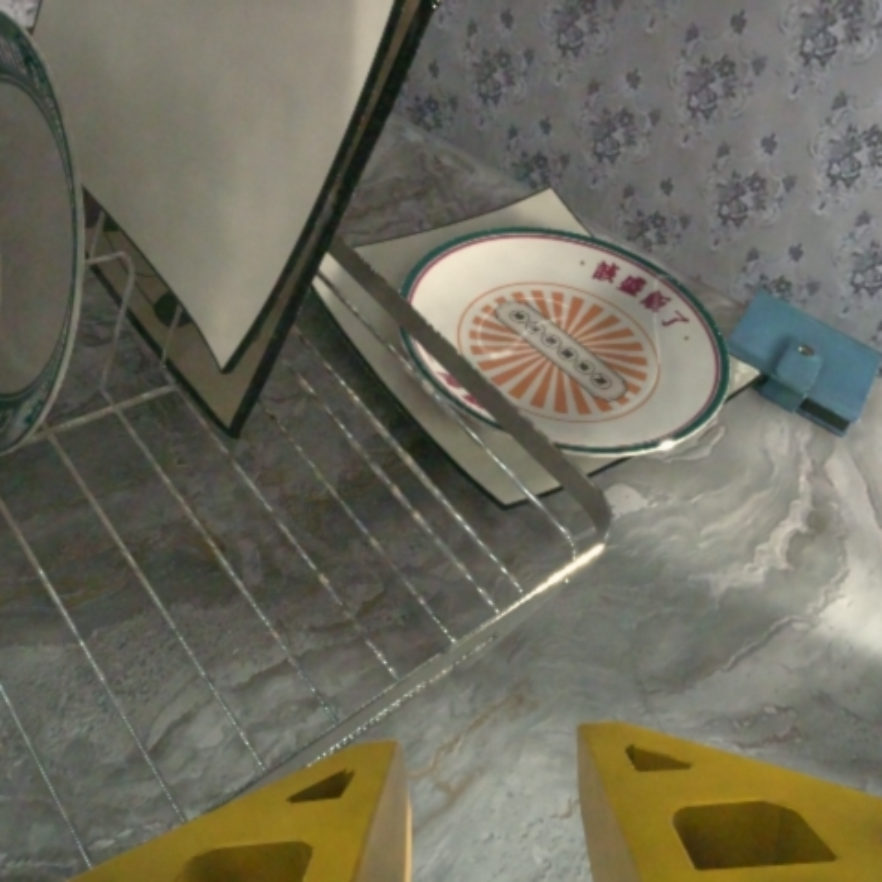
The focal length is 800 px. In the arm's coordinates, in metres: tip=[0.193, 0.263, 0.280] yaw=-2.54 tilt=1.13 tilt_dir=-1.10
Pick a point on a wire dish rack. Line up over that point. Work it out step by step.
Wire dish rack: at (394, 699)
Spot straight below the gripper: below the picture
Gap right in the picture: about 0.006 m
Gap up in the picture: about 0.063 m
Picture right, in the arm's axes = (cos(yaw), sin(yaw)) = (cos(-2.54), sin(-2.54)) = (-0.824, -0.566)
Picture up, in the arm's axes = (-sin(yaw), cos(yaw)) = (0.566, -0.824)
Move = gap right * picture right + gap up * picture up = 0.006 * (-0.824, -0.566) + 0.063 * (0.566, -0.824) = (0.031, -0.055) m
New position = tip + move = (0.193, 0.263) + (0.031, -0.055) = (0.224, 0.208) m
Distance to move = sqrt(0.031^2 + (-0.055)^2) = 0.063 m
Lined up already (within 0.02 m)? 0.063 >= 0.02, so no
